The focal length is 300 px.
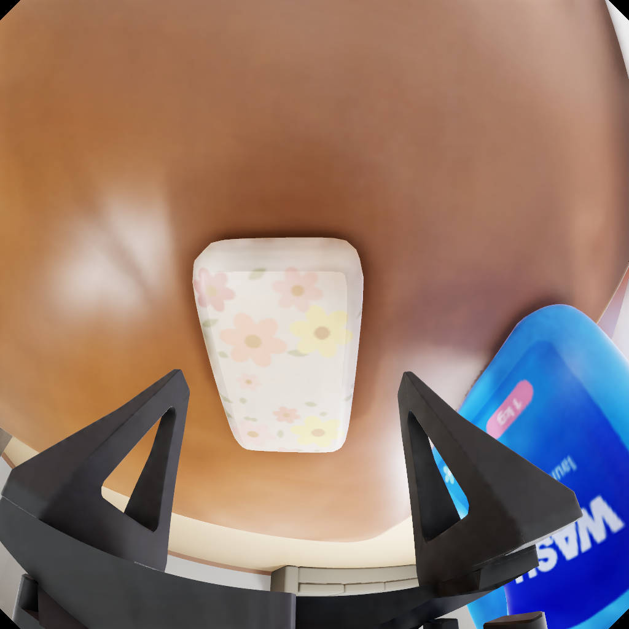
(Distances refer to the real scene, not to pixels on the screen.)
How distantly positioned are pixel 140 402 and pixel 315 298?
0.065 metres

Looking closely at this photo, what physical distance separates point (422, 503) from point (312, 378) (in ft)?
0.203

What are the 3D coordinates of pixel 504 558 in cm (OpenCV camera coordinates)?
(4.5, 5.8, 4.3)

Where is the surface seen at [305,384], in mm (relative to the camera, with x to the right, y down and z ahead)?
(-3, 27, 113)

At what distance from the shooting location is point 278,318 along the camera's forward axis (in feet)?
0.319

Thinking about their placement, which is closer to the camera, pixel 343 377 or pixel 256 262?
pixel 256 262

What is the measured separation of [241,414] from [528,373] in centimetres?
12.7

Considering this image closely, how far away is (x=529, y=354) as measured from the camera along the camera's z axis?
0.105 metres

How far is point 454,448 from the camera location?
64 millimetres

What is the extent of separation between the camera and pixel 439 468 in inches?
5.93

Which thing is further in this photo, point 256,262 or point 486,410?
point 486,410

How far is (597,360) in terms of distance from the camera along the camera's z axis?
0.250 feet

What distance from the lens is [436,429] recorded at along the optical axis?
75 millimetres

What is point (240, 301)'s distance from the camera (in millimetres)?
94

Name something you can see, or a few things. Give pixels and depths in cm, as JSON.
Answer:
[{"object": "beige patterned case", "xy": [287, 387], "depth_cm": 11.4}]

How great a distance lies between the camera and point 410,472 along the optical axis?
9.2cm

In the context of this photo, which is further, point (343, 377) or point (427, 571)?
point (343, 377)

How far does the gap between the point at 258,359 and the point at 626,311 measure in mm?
214
